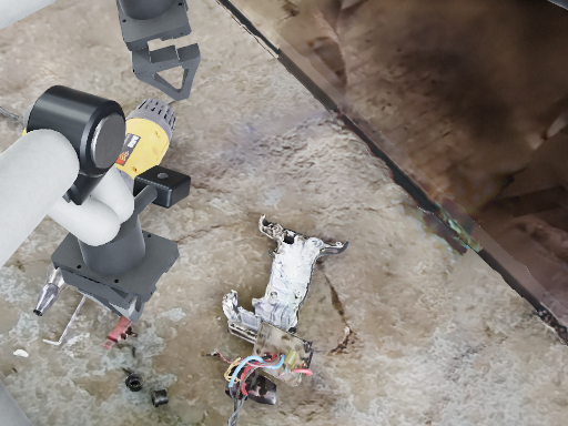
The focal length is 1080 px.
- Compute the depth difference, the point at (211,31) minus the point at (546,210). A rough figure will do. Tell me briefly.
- by 23 centimeters
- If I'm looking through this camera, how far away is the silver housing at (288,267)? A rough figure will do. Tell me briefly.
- Somewhere near 110 centimeters.
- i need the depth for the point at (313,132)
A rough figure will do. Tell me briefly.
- Roughly 125 centimeters.
